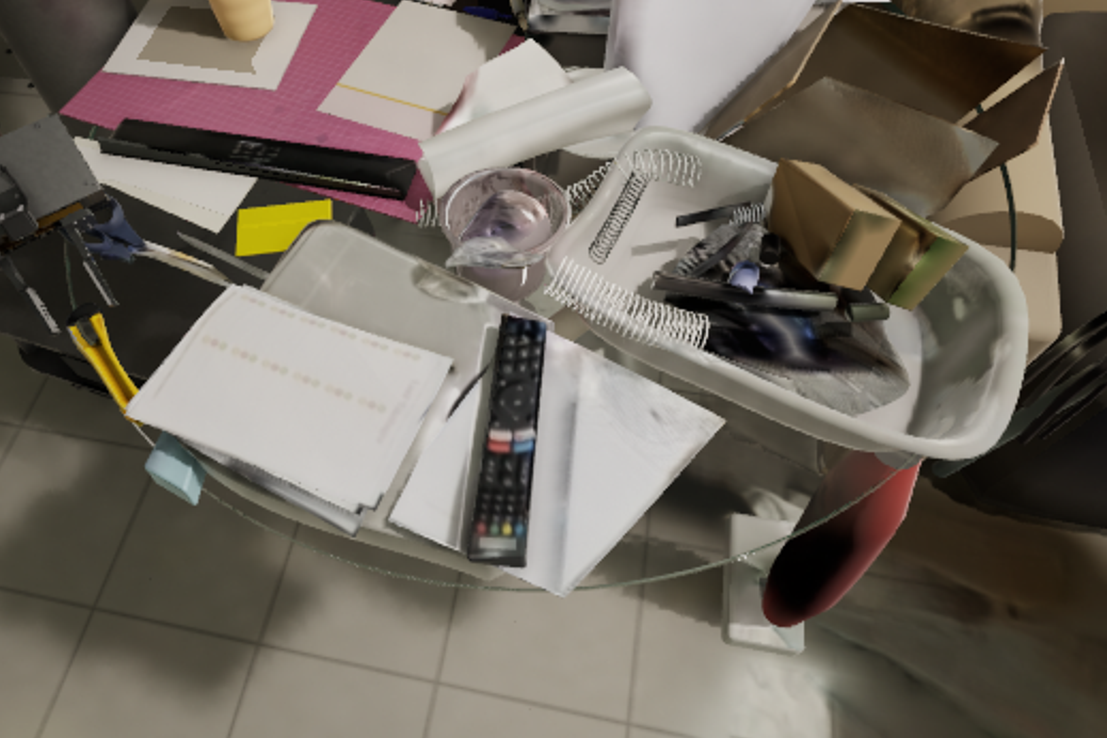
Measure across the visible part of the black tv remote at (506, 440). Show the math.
Real size ~ 3.7 cm
Endpoints: (484, 438), (535, 443)
Apparent size = sqrt((535 - 484)**2 + (443 - 438)**2) = 51 px
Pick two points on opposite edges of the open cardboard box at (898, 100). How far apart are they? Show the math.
Real size ~ 21.9 cm
Endpoints: (774, 55), (1031, 149)
Apparent size = sqrt((1031 - 774)**2 + (149 - 55)**2) = 274 px
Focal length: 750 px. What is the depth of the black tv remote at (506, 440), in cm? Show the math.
Distance from the camera = focal length * real size / apparent size = 750 * 3.7 / 51 = 54.4 cm
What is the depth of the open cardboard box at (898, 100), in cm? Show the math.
Distance from the camera = focal length * real size / apparent size = 750 * 21.9 / 274 = 59.9 cm
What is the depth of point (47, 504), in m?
1.426
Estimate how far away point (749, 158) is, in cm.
65.3
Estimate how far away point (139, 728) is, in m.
1.223
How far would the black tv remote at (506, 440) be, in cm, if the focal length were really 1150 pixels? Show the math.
Distance from the camera = focal length * real size / apparent size = 1150 * 3.7 / 51 = 83.4 cm
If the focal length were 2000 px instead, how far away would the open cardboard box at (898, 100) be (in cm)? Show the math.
Distance from the camera = focal length * real size / apparent size = 2000 * 21.9 / 274 = 159.9 cm
